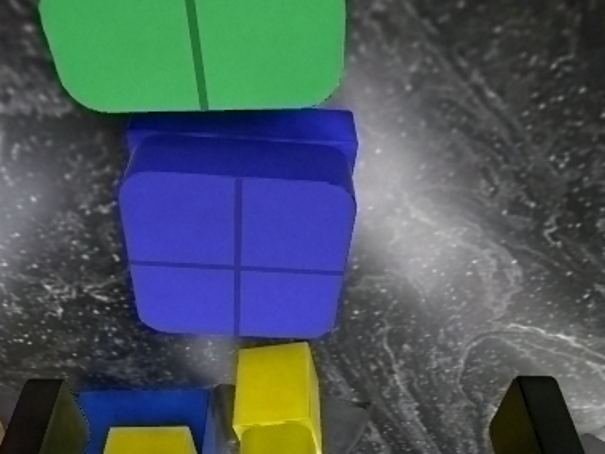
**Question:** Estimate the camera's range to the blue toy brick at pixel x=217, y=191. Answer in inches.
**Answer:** about 5.3 in

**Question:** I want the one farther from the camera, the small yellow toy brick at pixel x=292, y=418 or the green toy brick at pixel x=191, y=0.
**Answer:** the small yellow toy brick

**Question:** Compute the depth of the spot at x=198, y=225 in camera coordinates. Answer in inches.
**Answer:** about 5.6 in

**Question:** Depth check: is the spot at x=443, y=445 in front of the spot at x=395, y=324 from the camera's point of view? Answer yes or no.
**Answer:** no

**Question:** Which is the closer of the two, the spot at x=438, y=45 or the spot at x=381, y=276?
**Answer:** the spot at x=438, y=45

